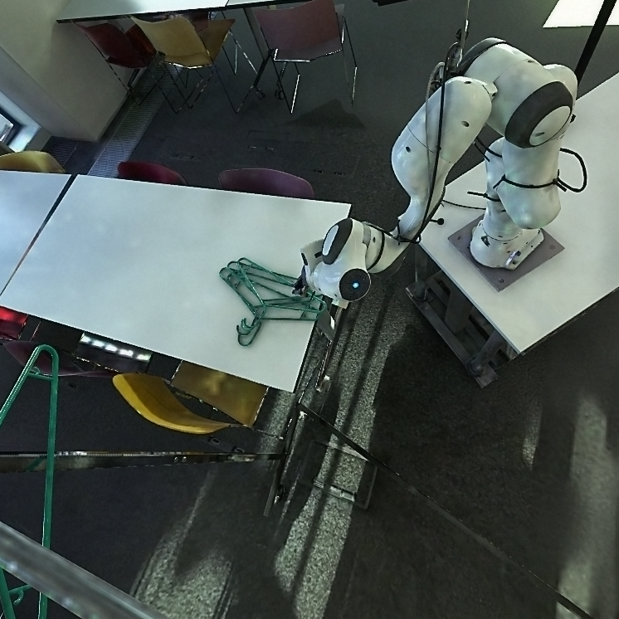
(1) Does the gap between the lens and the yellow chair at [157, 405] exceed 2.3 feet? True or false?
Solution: true
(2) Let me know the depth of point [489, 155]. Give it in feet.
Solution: 2.9 feet
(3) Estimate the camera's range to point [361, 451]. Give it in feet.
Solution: 5.4 feet
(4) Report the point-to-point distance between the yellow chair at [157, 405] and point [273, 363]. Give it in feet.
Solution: 1.7 feet
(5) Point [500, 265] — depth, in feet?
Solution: 3.7 feet
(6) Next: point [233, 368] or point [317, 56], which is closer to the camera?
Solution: point [233, 368]
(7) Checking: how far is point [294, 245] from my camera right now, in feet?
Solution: 4.7 feet
